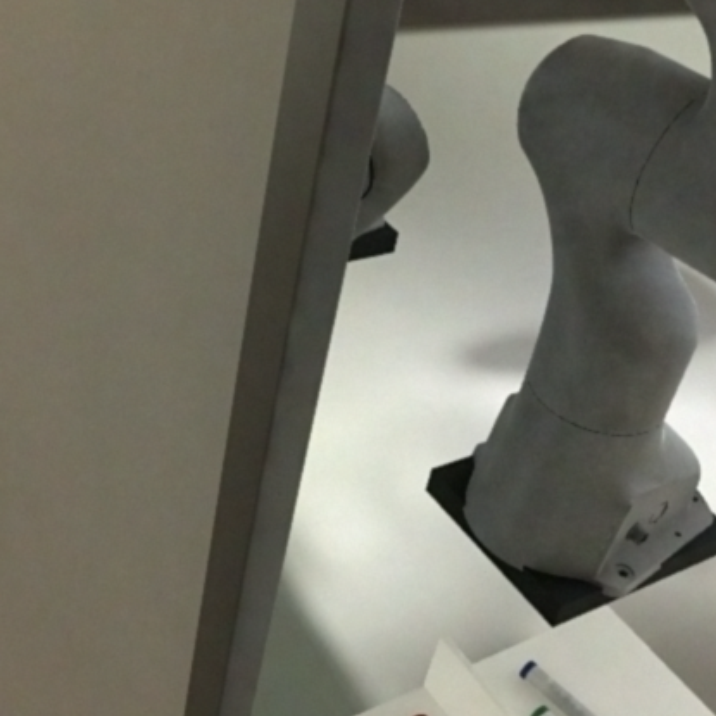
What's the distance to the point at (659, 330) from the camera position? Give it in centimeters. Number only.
86.3
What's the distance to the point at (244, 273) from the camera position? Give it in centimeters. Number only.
46.6
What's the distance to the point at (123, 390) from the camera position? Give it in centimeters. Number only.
60.9
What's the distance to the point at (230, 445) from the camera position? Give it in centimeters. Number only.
49.3
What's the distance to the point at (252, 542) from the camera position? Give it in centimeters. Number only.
49.5
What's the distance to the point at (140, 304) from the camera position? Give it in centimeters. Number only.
56.7
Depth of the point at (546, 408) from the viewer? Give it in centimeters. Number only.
91.6
